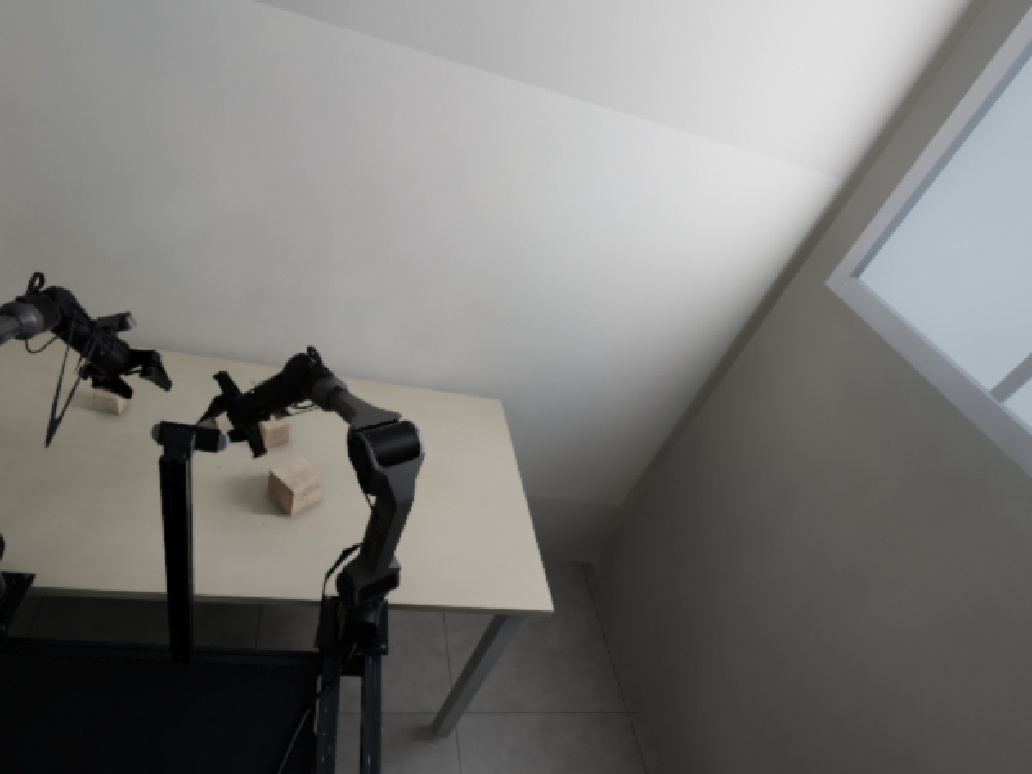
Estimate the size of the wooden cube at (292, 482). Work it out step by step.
Physical size ~ 12.0 cm
Endpoints: (274, 466), (315, 503)
Size in the image = sqrt((315 - 274)**2 + (503 - 466)**2) = 55 px
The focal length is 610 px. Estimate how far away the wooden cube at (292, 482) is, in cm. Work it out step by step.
Depth = focal length * physical size / size in the image = 610 * 12.0 / 55 = 133.1 cm
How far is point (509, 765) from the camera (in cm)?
179.8
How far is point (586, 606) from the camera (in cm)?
230.3
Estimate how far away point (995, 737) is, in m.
1.07
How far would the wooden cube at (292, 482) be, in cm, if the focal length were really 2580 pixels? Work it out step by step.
Depth = focal length * physical size / size in the image = 2580 * 12.0 / 55 = 562.9 cm
